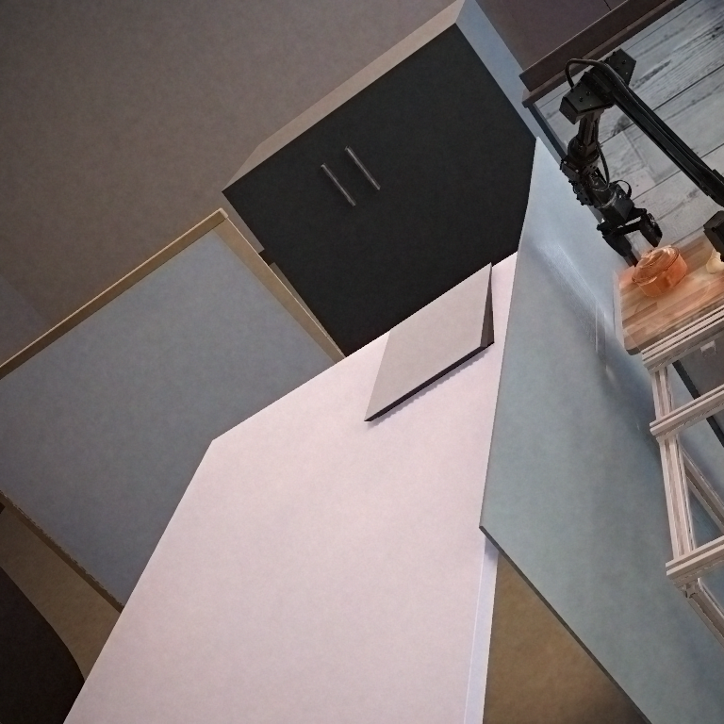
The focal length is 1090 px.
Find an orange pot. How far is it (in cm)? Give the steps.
Position in the image: (667, 276)
Edge pixels: (642, 290), (680, 256)
Apparent size = √((680 − 642)² + (290 − 256)²) = 51 px
True size ≈ 8.1 cm
Depth = focal length × true size / apparent size = 1090 × 8.1 / 51 = 173.1 cm
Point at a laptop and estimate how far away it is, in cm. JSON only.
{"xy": [446, 343], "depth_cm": 164.7}
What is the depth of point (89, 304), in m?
2.456
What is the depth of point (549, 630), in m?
2.187
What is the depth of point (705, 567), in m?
1.104
